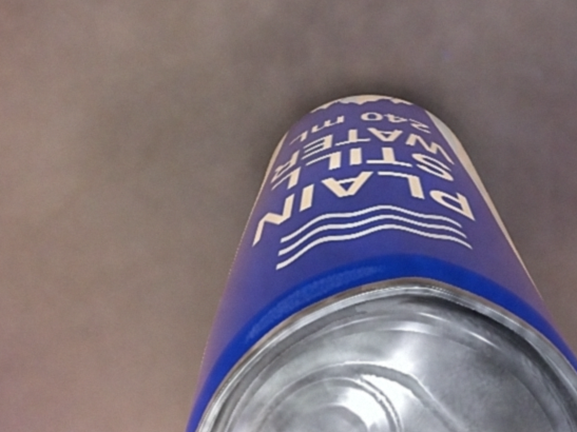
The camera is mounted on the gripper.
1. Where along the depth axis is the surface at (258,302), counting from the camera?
about 111 millimetres
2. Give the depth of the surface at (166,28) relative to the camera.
about 223 millimetres
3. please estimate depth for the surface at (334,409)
about 103 millimetres
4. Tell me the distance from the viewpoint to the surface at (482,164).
about 227 millimetres
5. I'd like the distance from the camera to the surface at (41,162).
about 235 millimetres
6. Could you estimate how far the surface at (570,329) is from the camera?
about 239 millimetres
